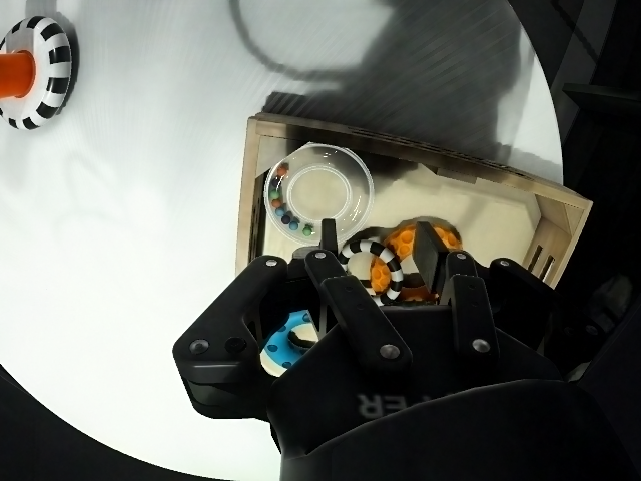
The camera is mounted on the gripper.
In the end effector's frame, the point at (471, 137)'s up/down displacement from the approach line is 4.2 cm up.
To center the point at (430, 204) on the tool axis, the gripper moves 6.3 cm right and 1.7 cm down.
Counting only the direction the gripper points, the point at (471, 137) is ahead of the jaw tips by 9.7 cm.
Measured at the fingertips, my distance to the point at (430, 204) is 11.4 cm.
